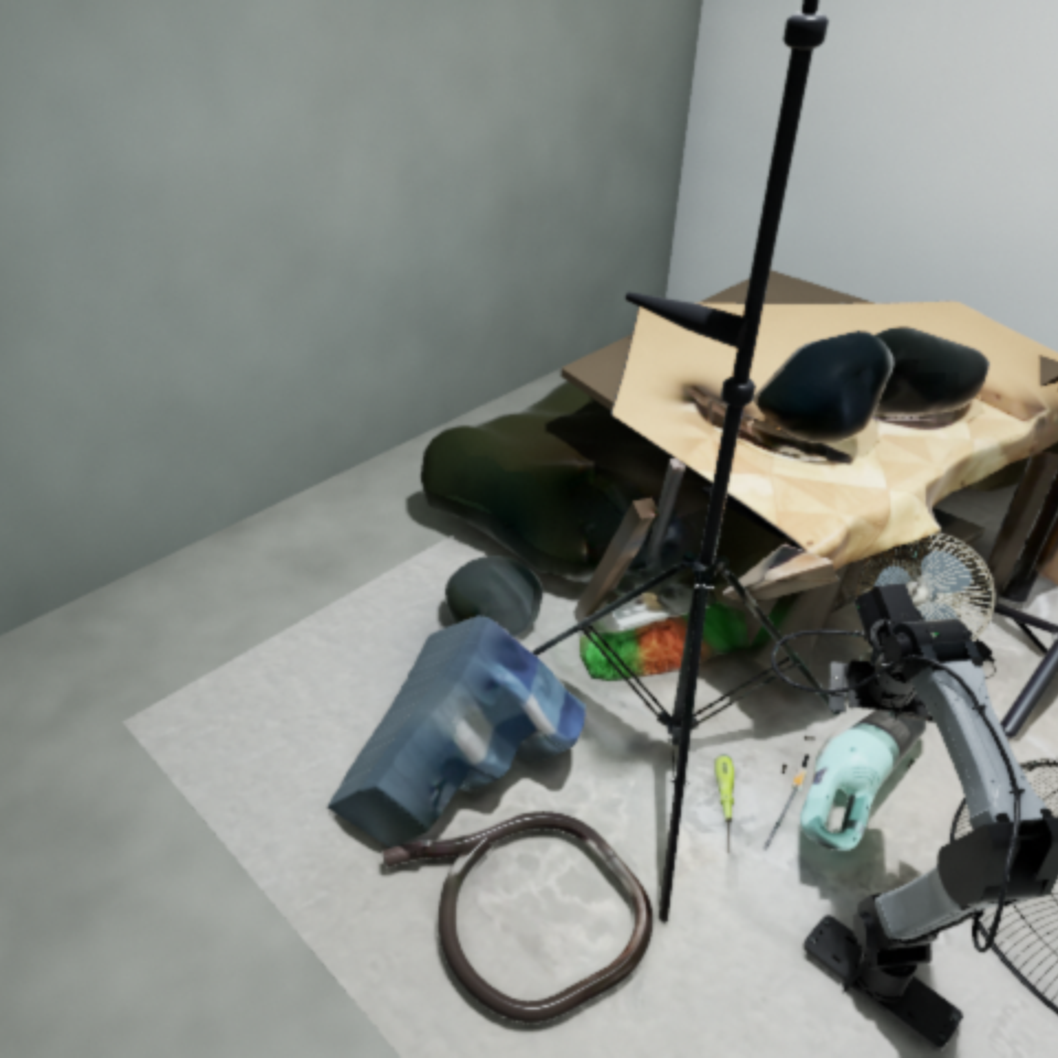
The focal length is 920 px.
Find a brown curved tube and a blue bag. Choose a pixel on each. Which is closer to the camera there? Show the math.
Brown curved tube: at (474, 984), depth ~ 126.6 cm
Blue bag: at (494, 697), depth ~ 152.3 cm
Depths: 126.6 < 152.3
Closer: brown curved tube
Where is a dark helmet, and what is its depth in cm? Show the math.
Position in the image: (849, 378)
Edges: (783, 363), (860, 434)
Apparent size = sqrt((860 - 783)**2 + (434 - 363)**2) = 105 px
Real size ~ 16.9 cm
Depth = focal length * real size / apparent size = 920 * 16.9 / 105 = 148.1 cm
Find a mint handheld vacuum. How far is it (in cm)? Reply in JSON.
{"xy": [856, 754], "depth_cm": 149.2}
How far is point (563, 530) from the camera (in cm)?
186.1
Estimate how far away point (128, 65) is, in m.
1.605
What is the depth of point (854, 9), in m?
2.275
